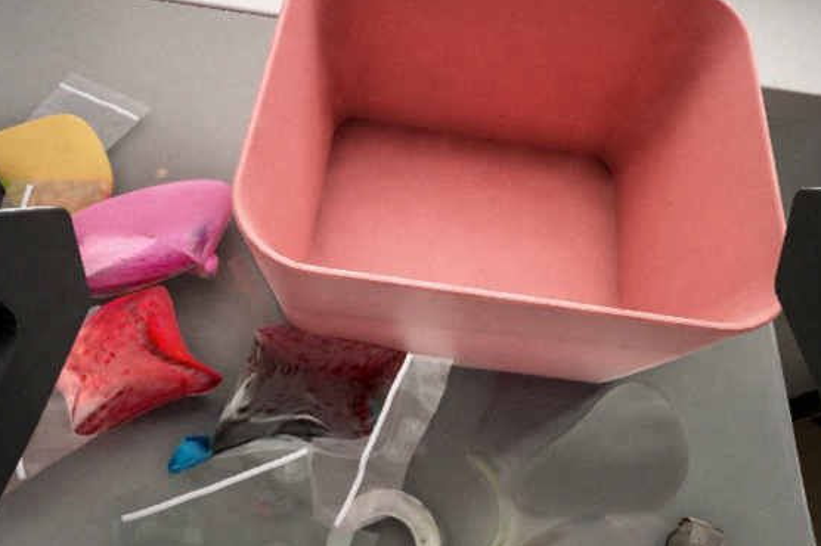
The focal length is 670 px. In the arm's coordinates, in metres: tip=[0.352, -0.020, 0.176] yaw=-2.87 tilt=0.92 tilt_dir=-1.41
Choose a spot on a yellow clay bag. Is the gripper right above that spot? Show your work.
Yellow clay bag: at (49, 145)
Going straight down, the gripper lands at: (362, 459)
Error right in the picture: about -0.146 m
Error up in the picture: about 0.131 m
Picture right, in the arm's axes = (cos(yaw), sin(yaw)) = (cos(-2.87), sin(-2.87)) = (-0.963, -0.268)
Picture up, in the arm's axes = (-sin(yaw), cos(yaw)) = (0.268, -0.963)
Move = error right * picture right + error up * picture up = -0.146 * (-0.963, -0.268) + 0.131 * (0.268, -0.963) = (0.176, -0.087) m
New position = tip + move = (0.352, -0.020) + (0.176, -0.087) = (0.528, -0.107) m
Distance to move = sqrt(0.176^2 + (-0.087)^2) = 0.196 m
Lined up (within 0.02 m)? 0.196 >= 0.02, so no
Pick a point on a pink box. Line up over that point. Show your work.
Pink box: at (640, 136)
Going straight down, the gripper lands at: (362, 459)
Error right in the picture: about 0.121 m
Error up in the picture: about 0.145 m
Picture right, in the arm's axes = (cos(yaw), sin(yaw)) = (cos(-2.87), sin(-2.87)) = (-0.963, -0.268)
Picture up, in the arm's axes = (-sin(yaw), cos(yaw)) = (0.268, -0.963)
Move = error right * picture right + error up * picture up = 0.121 * (-0.963, -0.268) + 0.145 * (0.268, -0.963) = (-0.078, -0.172) m
New position = tip + move = (0.352, -0.020) + (-0.078, -0.172) = (0.274, -0.192) m
Distance to move = sqrt((-0.078)^2 + (-0.172)^2) = 0.189 m
Lined up before the move (within 0.02 m)? 0.189 >= 0.02, so no
